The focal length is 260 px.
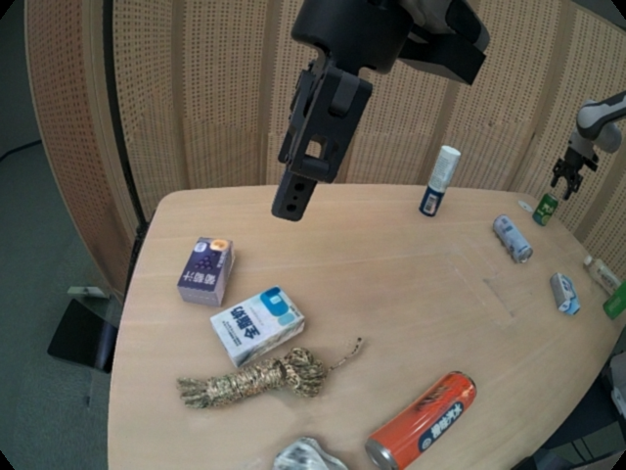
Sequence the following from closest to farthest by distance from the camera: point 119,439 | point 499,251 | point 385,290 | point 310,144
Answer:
1. point 119,439
2. point 385,290
3. point 499,251
4. point 310,144

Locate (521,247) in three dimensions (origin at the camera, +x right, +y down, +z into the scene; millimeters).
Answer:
(498, 29, 485)

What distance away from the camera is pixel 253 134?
4.086ft

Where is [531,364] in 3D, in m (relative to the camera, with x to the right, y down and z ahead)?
(0.383, 0.227, 0.304)

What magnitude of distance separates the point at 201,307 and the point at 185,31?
97.6cm

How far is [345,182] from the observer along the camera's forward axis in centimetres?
157.7

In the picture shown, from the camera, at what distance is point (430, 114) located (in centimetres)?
123.0

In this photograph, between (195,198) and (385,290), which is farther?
(195,198)

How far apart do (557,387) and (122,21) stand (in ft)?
3.83

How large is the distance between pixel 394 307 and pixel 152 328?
36.8 centimetres

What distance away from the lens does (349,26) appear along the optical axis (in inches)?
4.46

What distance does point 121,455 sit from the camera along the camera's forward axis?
16.6 cm

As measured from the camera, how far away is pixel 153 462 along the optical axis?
174 mm

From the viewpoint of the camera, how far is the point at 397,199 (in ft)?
2.11

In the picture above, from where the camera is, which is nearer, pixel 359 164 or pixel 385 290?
pixel 385 290

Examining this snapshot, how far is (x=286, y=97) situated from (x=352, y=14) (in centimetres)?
121.7

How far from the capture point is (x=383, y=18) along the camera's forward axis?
0.359 feet
